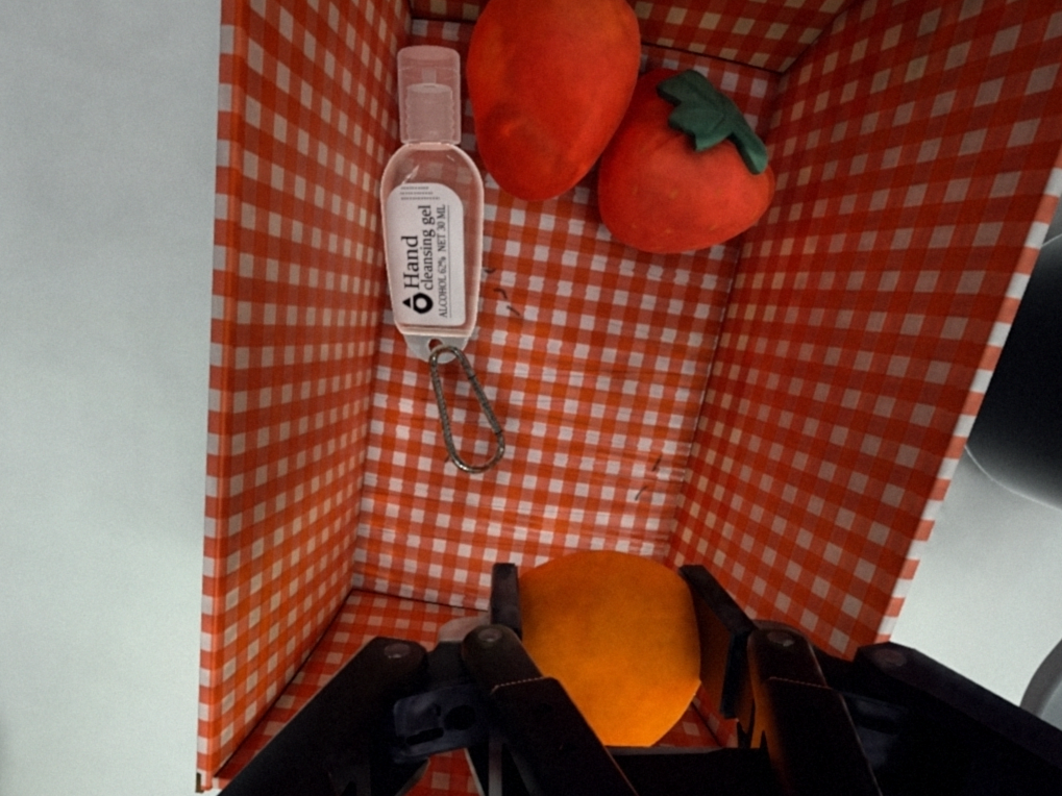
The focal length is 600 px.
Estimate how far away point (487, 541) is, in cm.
24.0
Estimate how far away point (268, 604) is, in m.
0.177
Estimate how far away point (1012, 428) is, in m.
0.206
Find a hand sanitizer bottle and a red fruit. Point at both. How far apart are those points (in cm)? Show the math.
Hand sanitizer bottle: pixel (436, 201), depth ≈ 19.0 cm
Red fruit: pixel (661, 202), depth ≈ 17.1 cm
Gap across the image ≈ 6.6 cm
Depth gap = 19.0 - 17.1 = 1.9 cm
Total distance = √(gap across the image² + depth gap²) = √(6.6² + 1.9²) = 6.9 cm
